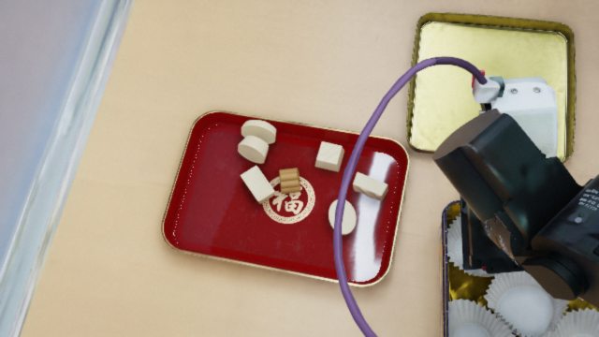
Find the depth of the white chocolate cube @ 332,154. Answer in m.
around 0.902 meters
Find the depth of the white chocolate block @ 256,188. Answer in m.
around 0.895 meters
Find the depth of the point at 449,158. Answer in m.
around 0.595 meters
Find the depth of the brown chocolate @ 290,178. Answer in m.
around 0.891 meters
Find the depth of the point at 81,20. Answer in m.
around 1.001 meters
